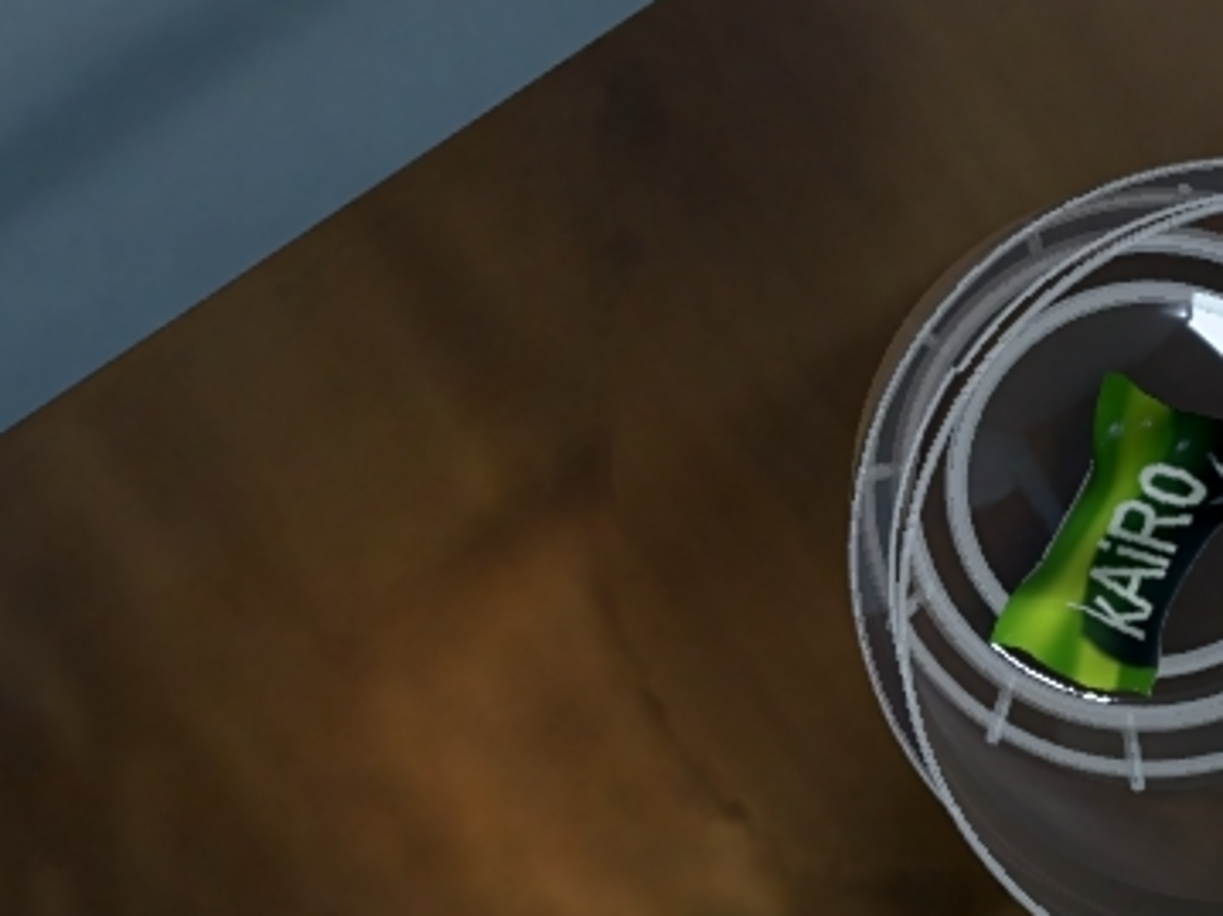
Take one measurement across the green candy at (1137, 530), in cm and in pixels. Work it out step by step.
Physical size ≈ 4.3 cm
Opposite edges: (1072, 677), (1191, 412)
Size in the image = √((1191 - 1072)² + (677 - 412)²) = 290 px
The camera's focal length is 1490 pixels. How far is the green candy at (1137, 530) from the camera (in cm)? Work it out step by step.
Distance = focal length × physical size / size in the image = 1490 × 4.3 / 290 = 22.1 cm
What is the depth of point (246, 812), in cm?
23.6
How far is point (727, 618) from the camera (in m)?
0.232
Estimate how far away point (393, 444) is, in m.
0.231
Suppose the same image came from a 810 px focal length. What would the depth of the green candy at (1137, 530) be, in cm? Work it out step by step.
Distance = focal length × physical size / size in the image = 810 × 4.3 / 290 = 12.0 cm
